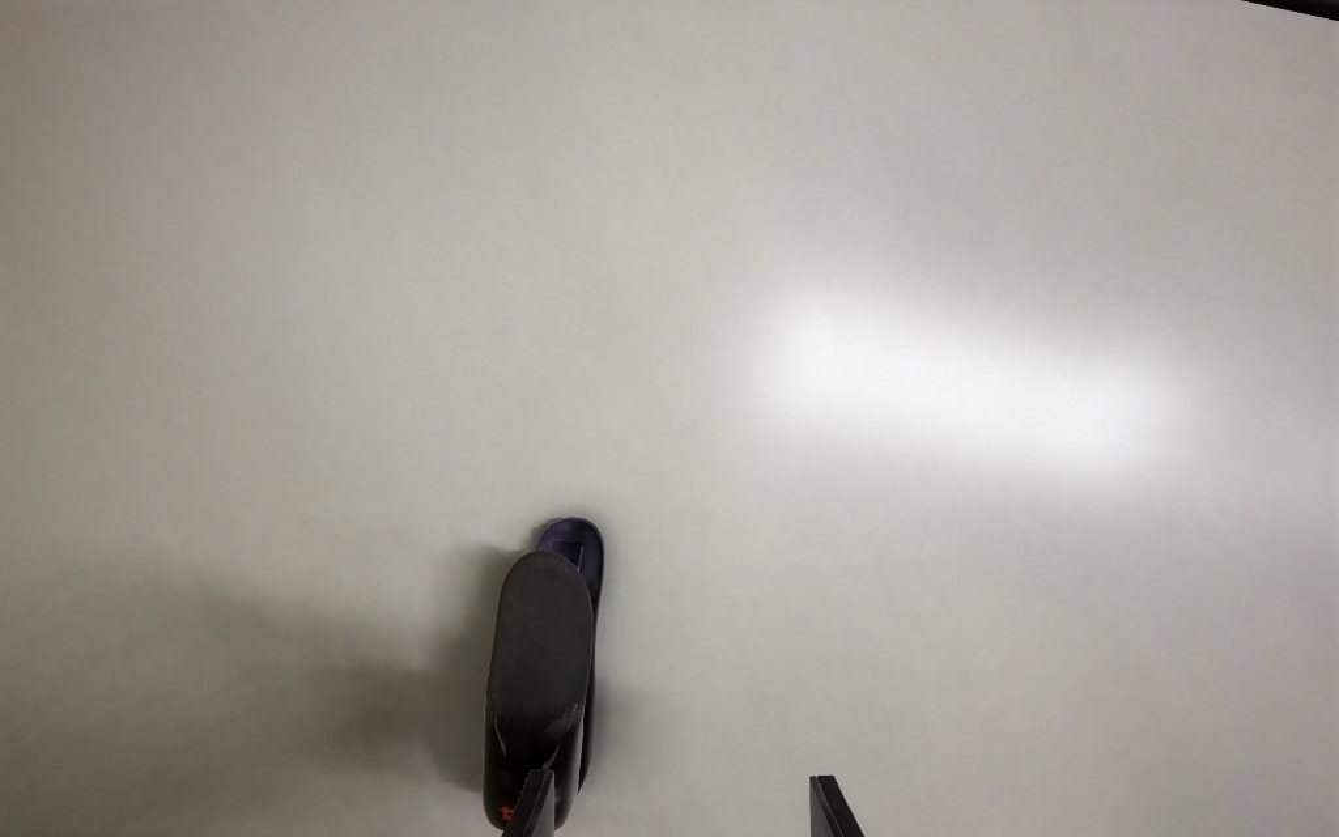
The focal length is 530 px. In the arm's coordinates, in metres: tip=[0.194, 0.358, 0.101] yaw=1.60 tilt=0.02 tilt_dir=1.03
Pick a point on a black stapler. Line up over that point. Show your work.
Black stapler: at (542, 612)
Going straight down, the gripper lands at: (673, 649)
Offset right in the picture ~ -0.053 m
Offset up in the picture ~ 0.036 m
Picture right, in the arm's axes = (cos(yaw), sin(yaw)) = (cos(1.60), sin(1.60)) = (-0.029, 1.000)
Picture up, in the arm's axes = (-sin(yaw), cos(yaw)) = (-1.000, -0.029)
Move = offset right * picture right + offset up * picture up = -0.053 * (-0.029, 1.000) + 0.036 * (-1.000, -0.029) = (-0.034, -0.054) m
New position = tip + move = (0.194, 0.358) + (-0.034, -0.054) = (0.160, 0.304) m
Distance to move = sqrt((-0.034)**2 + (-0.054)**2) = 0.064 m
Lined up before the move (within 0.02 m)? 0.064 >= 0.02, so no
